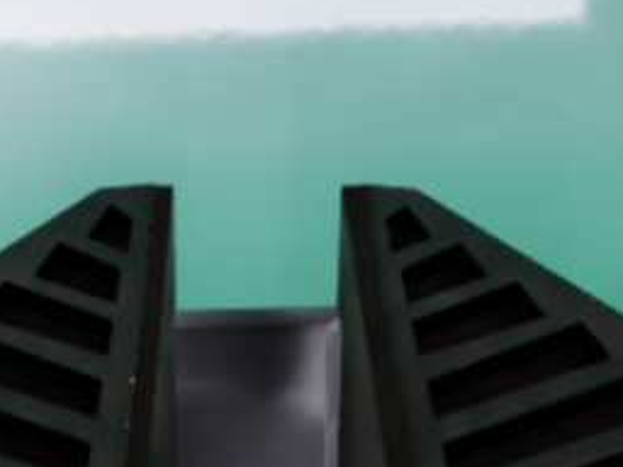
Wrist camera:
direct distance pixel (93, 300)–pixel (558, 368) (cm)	2.4
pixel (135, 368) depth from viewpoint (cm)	7.8
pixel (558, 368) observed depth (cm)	8.1
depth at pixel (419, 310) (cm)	8.3
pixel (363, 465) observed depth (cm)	8.2
